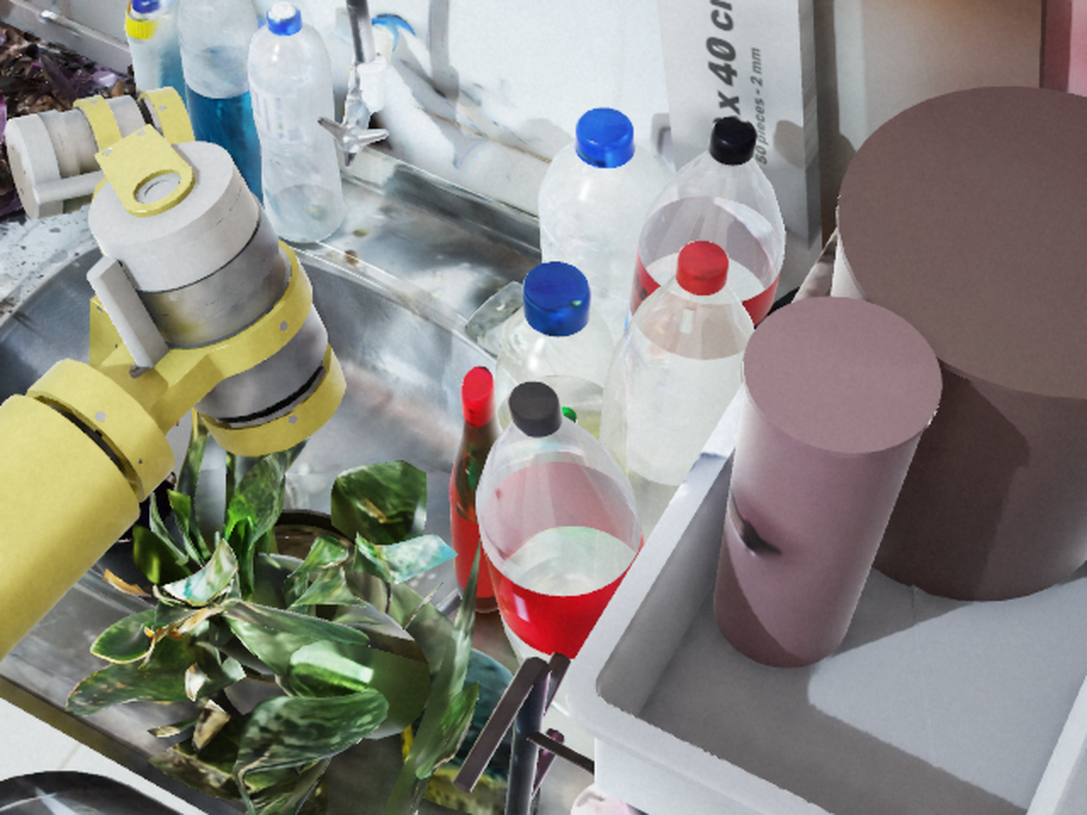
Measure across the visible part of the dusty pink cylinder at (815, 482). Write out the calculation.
Real span: about 9.3 cm
Endpoints: (732, 472), (898, 493)
Span in pixels = sqrt((898 - 732)^2 + (493 - 472)^2) = 167 px
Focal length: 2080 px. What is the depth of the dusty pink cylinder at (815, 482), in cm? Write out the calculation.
Depth = focal length * real span / span in pixels = 2080 * 9.3 / 167 = 115.8 cm
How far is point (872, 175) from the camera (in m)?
1.197
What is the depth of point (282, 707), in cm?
123.8
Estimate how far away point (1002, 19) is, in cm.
128.9
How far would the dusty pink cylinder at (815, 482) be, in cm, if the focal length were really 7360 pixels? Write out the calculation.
Depth = focal length * real span / span in pixels = 7360 * 9.3 / 167 = 409.9 cm
